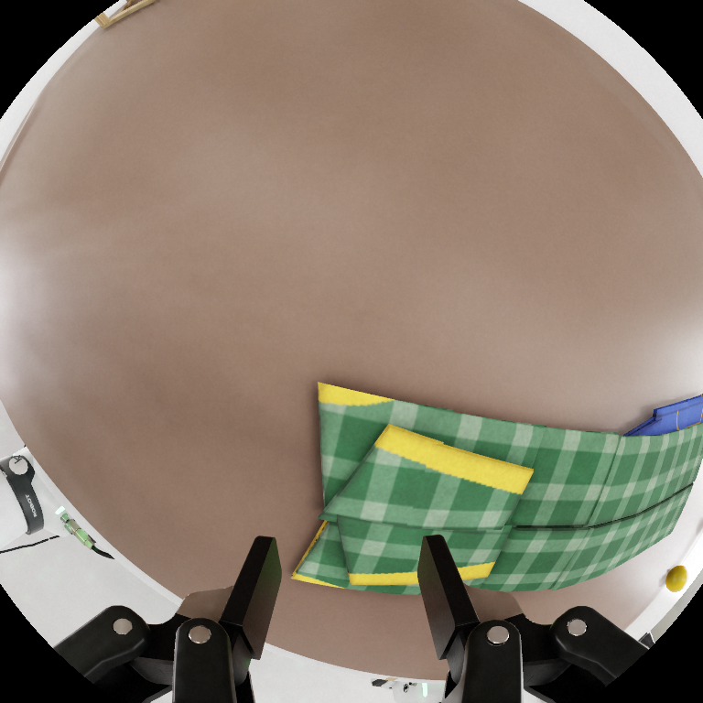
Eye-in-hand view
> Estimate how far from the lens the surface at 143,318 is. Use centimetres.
The depth is 16.3 cm.
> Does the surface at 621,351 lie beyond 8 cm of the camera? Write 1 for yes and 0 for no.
1
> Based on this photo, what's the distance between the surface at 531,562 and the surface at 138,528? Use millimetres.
I get 339 mm.
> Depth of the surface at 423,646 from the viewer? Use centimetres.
Roughly 18.6 cm.
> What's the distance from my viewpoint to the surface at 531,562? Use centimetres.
It's 15.7 cm away.
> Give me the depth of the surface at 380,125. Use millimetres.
149 mm or so.
